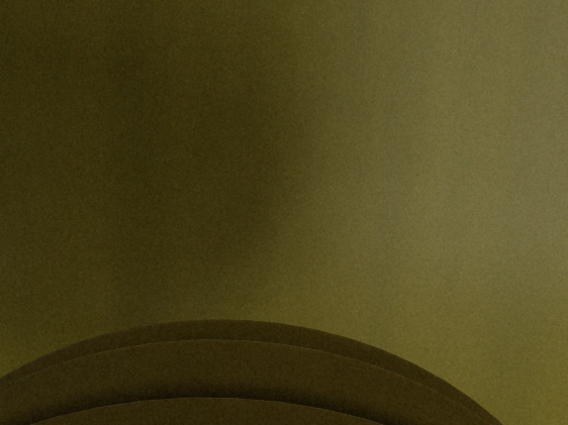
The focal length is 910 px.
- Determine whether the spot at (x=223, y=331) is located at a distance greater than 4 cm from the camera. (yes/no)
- yes
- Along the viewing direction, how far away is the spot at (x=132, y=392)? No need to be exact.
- 7 cm
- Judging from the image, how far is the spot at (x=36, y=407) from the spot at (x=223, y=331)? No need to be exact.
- 2 cm
